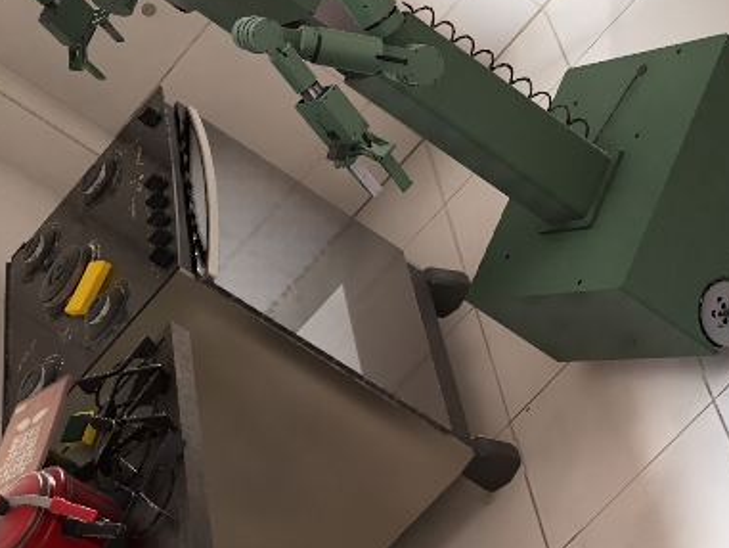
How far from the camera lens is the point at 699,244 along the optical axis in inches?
172.74

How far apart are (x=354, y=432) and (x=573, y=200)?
69.4 cm

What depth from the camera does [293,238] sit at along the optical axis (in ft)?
16.421

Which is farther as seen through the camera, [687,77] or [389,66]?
[687,77]

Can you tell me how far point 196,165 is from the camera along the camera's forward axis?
4.933 meters

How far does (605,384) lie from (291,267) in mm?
706

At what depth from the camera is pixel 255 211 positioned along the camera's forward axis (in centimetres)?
496.9

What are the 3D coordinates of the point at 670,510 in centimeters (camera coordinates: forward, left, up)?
(436.0, -58.1, -44.8)

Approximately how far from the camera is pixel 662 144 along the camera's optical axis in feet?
14.550

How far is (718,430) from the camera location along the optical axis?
4371 millimetres

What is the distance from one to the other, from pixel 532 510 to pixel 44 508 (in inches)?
47.87

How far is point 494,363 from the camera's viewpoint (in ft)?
16.985

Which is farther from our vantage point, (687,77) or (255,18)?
(687,77)

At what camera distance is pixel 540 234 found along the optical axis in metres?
4.636

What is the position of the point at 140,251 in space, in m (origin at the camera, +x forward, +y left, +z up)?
(4.691, 0.456, 0.045)

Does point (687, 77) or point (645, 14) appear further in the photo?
point (645, 14)

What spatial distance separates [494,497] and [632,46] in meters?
1.201
